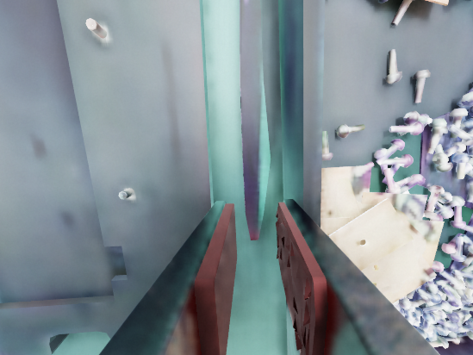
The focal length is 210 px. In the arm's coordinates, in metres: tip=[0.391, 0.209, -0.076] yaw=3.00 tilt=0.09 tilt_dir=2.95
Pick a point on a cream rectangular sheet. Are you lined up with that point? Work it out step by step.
Cream rectangular sheet: at (380, 219)
Where the gripper would land: (249, 210)
Gap right in the image ≈ 0.054 m
Gap up in the image ≈ -0.002 m
Image right, in the arm's axes = (cos(yaw), sin(yaw)) = (cos(3.00), sin(3.00)) = (-0.990, 0.141)
Image up, in the arm's axes = (-sin(yaw), cos(yaw)) = (-0.141, -0.990)
Move = gap right × image right + gap up × image up = 0.054 × (-0.990, 0.141) + (-0.002) × (-0.141, -0.990) = (-0.053, 0.010) m
New position = tip + move = (0.391, 0.209) + (-0.053, 0.010) = (0.338, 0.219) m
Length of the move = √((-0.053)² + 0.010²) = 0.054 m
Lined up (within 0.02 m)? 0.054 ≥ 0.02, so no
